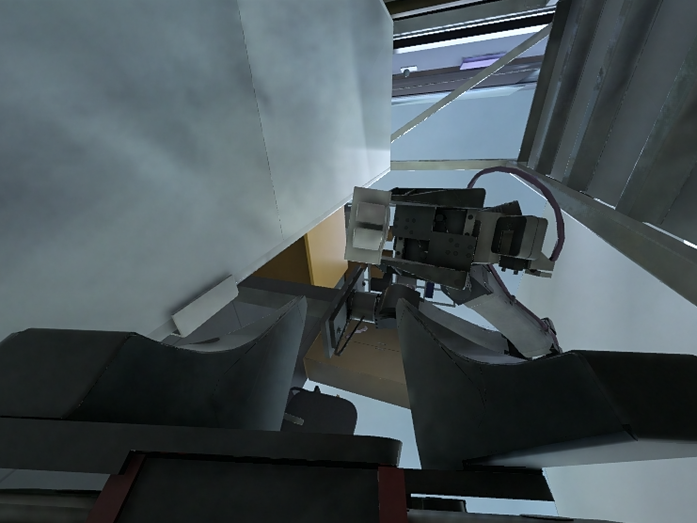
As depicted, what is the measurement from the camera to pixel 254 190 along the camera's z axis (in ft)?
0.822

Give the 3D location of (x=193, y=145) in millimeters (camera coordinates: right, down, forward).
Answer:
(-116, -87, 185)

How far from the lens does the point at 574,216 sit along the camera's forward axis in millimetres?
355

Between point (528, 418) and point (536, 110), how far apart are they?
3.068 ft

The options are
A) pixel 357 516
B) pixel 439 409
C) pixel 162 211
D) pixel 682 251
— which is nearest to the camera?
pixel 357 516

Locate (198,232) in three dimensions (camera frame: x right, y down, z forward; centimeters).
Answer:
(-12.0, -2.3, 19.6)

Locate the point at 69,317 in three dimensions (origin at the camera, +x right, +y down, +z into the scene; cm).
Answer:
(-14.8, 3.0, 13.0)

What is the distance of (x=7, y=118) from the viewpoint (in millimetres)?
106

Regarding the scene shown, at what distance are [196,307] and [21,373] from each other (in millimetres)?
181

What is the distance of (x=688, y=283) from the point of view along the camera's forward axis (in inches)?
7.40

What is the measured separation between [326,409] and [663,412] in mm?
2017

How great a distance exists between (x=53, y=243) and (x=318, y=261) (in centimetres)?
153.1

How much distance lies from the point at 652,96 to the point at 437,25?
1.932ft

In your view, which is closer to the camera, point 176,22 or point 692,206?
point 176,22

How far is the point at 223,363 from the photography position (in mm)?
61

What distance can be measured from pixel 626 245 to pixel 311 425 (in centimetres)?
191.5

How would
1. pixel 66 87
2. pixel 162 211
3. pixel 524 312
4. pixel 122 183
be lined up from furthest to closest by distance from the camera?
pixel 524 312 → pixel 162 211 → pixel 122 183 → pixel 66 87

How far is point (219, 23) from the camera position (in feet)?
0.642

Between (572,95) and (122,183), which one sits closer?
(122,183)

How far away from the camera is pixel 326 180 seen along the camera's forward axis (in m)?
0.407

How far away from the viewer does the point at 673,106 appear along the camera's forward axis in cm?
25.1

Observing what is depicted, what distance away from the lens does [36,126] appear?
0.114 m

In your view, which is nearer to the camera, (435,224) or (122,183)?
(122,183)
